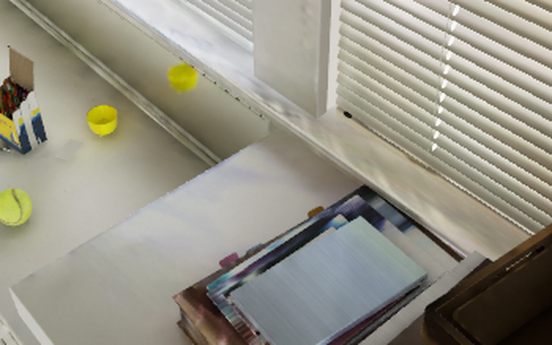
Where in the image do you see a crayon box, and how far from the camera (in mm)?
(14, 133), 1426 mm

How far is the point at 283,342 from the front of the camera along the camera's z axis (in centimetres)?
84.2

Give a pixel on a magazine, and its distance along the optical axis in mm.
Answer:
(429,267), 935 mm

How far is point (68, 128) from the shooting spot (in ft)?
4.974

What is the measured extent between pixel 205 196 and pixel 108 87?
0.595 m

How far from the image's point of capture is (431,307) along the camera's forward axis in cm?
68.4

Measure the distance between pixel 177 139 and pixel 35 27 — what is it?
51.9 cm

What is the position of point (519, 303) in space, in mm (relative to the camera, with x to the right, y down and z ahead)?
(213, 115, 763)

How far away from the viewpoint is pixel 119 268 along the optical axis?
3.315 feet

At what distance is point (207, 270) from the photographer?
100.9 centimetres

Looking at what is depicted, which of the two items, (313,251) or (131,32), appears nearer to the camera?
(313,251)

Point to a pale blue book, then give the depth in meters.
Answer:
[311, 285], 0.893 meters

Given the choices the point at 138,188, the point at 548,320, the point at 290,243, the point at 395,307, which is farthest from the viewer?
the point at 138,188

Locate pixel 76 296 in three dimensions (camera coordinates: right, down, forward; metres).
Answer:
(-0.244, 0.153, 0.979)

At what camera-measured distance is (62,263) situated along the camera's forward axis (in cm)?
101.6

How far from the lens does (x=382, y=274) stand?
90.4 cm

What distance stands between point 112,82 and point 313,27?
70.8 centimetres

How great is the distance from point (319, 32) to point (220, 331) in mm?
379

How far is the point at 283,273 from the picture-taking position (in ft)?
2.971

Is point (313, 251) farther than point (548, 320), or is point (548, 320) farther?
point (313, 251)
